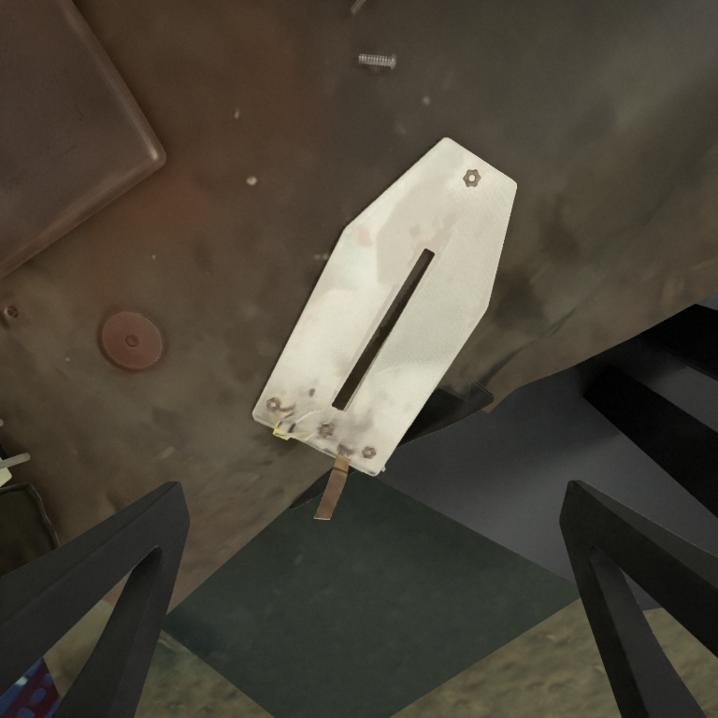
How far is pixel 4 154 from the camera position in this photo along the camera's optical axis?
19.6 cm

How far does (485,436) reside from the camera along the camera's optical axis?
22.22 inches

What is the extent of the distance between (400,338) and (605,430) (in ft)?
1.466

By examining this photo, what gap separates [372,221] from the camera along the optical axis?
210 millimetres

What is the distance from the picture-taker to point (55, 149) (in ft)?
0.638

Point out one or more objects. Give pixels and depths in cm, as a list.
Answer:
- pinkish-brown disc (143, 347): 23.1 cm
- white slotted plate (469, 207): 20.7 cm

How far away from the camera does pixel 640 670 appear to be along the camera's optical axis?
8.4 centimetres

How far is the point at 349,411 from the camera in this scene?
24.2 cm

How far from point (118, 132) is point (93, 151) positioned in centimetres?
1.4

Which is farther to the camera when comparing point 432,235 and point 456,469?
point 456,469

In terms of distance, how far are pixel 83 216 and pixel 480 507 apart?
1.808 feet

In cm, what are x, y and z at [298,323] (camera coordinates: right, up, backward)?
(-3.0, 1.8, -22.6)

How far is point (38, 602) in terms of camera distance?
2.53 inches

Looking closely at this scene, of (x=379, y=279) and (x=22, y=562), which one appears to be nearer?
(x=379, y=279)

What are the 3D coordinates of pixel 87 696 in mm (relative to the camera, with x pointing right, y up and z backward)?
(-50, -62, -83)

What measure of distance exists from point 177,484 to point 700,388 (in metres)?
0.624

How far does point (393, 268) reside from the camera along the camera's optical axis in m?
0.217
